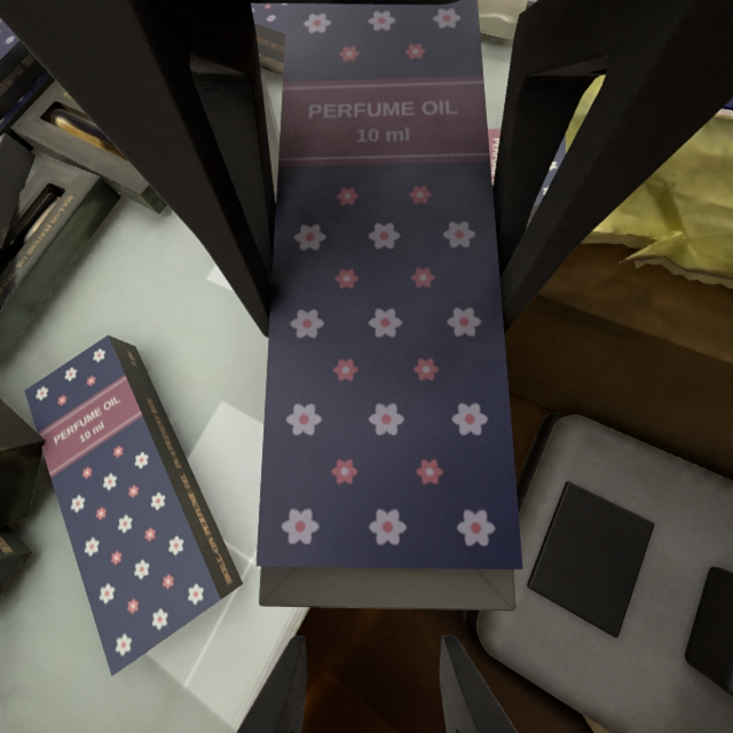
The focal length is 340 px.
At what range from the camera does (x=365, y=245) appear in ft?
0.30

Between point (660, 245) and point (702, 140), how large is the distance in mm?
93

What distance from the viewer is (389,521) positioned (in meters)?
0.08

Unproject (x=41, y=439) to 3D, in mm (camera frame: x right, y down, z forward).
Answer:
(-183, 41, 192)

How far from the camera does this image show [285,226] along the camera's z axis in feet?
0.30

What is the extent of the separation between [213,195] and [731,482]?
90.0 cm

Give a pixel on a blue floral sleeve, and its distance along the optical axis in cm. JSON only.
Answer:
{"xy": [387, 337], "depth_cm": 8.6}

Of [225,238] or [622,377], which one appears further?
[622,377]

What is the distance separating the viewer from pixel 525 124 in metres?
0.09

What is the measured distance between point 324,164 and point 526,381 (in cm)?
77.1

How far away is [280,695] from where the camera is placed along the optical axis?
6.3cm

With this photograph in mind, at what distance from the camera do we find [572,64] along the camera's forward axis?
64 millimetres

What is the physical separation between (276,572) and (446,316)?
0.240 ft

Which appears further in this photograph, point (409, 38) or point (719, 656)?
point (719, 656)

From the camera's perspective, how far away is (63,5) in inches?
1.60

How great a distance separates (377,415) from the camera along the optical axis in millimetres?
83

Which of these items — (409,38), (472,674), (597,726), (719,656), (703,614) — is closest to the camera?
(472,674)

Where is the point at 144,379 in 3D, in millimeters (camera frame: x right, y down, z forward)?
(-139, 8, 214)

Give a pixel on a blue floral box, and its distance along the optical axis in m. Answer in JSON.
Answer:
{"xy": [126, 525], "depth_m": 0.174}
